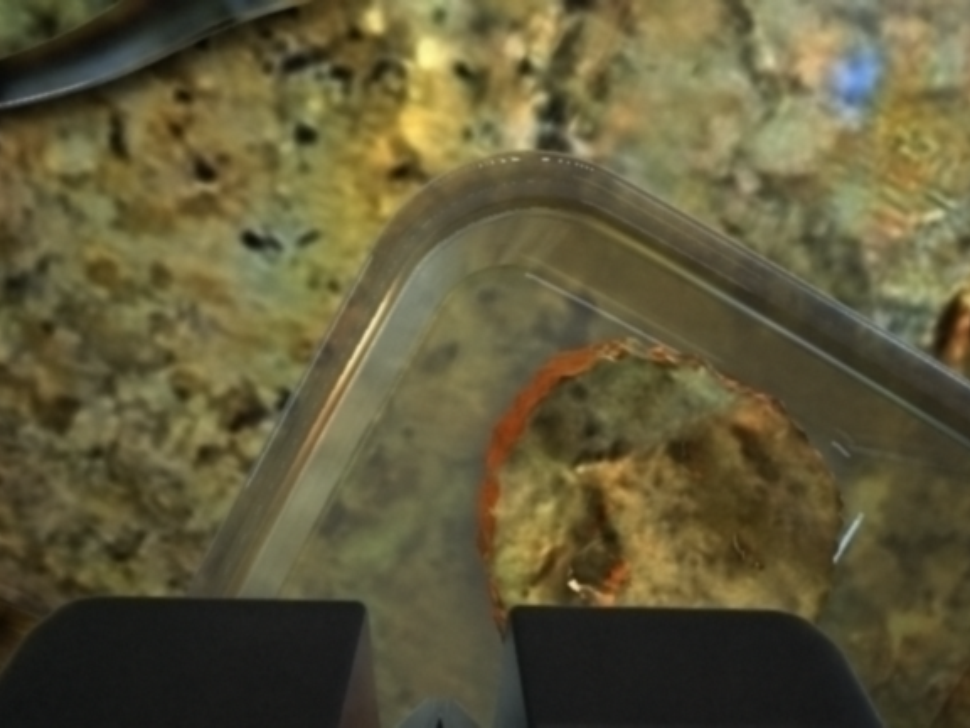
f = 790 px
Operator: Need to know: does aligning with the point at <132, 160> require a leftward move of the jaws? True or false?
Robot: true
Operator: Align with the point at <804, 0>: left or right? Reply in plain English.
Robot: The lateral correction needed for the point at <804, 0> is to the right.
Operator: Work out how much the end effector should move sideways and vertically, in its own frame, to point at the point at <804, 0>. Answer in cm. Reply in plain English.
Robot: To line the gripper up with the point at <804, 0> in its own frame, it should move 8.6 cm right and 12.1 cm up.
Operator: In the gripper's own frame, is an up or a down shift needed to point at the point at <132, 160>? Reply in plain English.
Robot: For pointing at the point at <132, 160>, the required vertical shift in the gripper's frame is up.
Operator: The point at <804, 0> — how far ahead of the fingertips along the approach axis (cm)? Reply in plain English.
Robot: Only counting the approach direction, the point at <804, 0> is forward of the fingertip plane by 10.2 cm.
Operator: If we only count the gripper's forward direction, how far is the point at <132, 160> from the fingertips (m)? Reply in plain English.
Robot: Projected onto the approach axis, the distance from the fingertips to the point at <132, 160> comes to 0.078 m.
